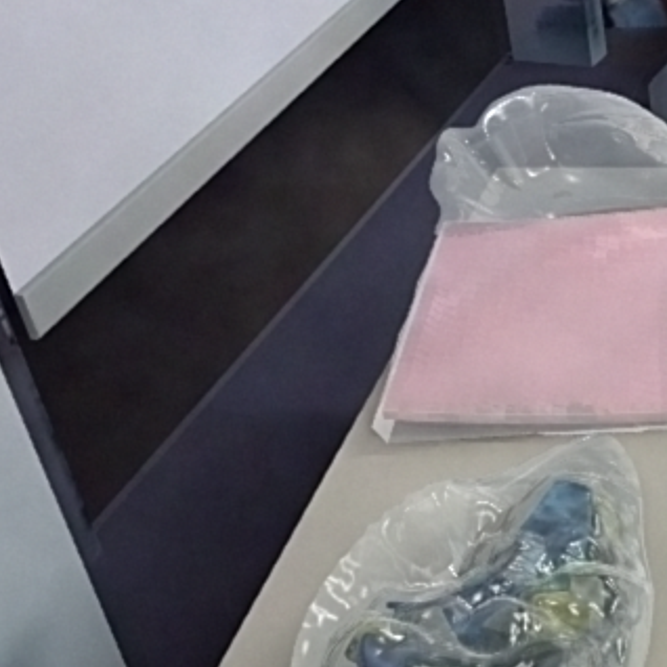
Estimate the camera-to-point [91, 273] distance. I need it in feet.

Approx. 3.5 ft.

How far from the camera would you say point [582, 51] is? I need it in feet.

Approx. 7.2 ft.

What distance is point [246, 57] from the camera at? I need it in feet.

Approx. 4.0 ft.

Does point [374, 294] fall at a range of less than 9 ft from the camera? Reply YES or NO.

YES.

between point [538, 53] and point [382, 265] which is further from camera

Point [538, 53].

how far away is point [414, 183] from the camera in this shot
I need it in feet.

Approx. 6.5 ft.

